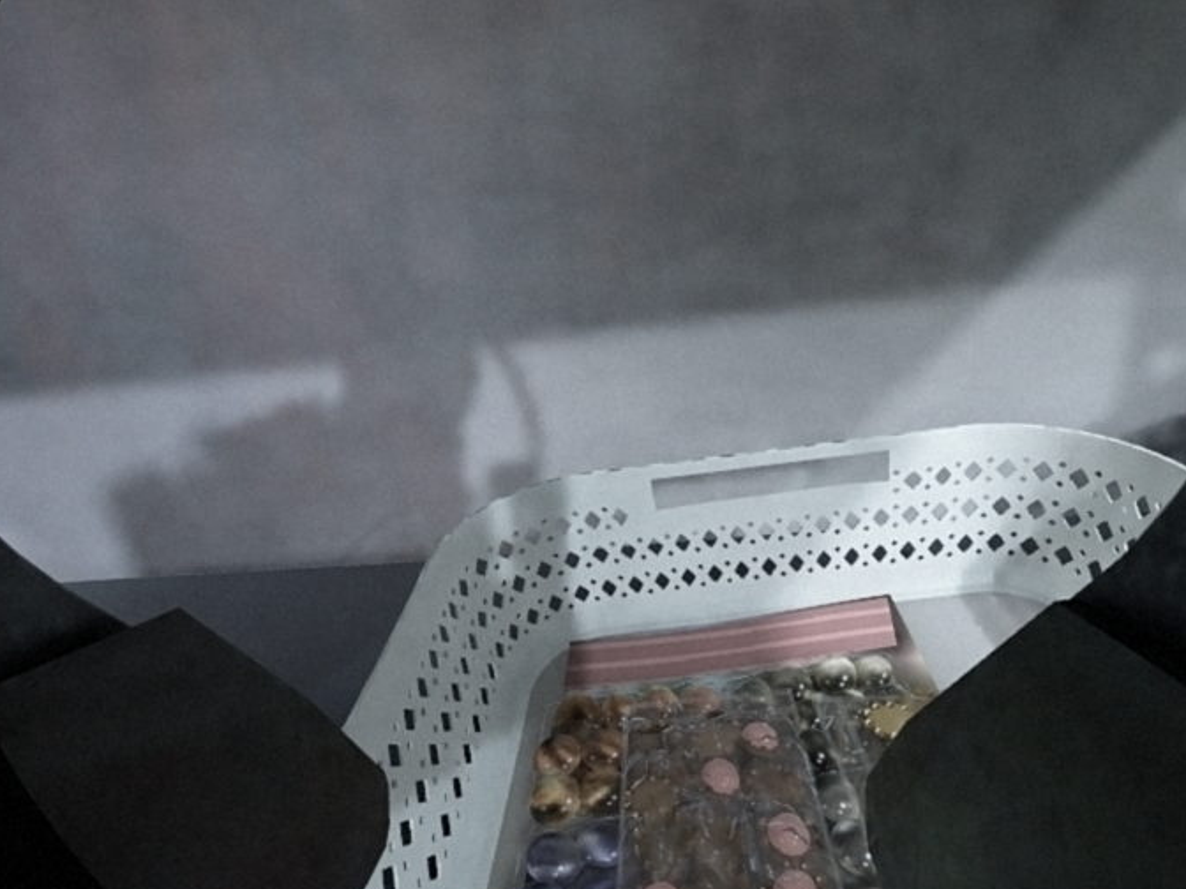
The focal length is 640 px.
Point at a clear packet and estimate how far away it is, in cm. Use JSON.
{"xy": [685, 838], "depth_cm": 16.7}
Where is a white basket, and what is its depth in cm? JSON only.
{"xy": [491, 810], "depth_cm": 20.6}
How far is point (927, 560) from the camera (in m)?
0.274
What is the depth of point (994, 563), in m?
0.272
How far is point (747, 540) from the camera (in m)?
0.274
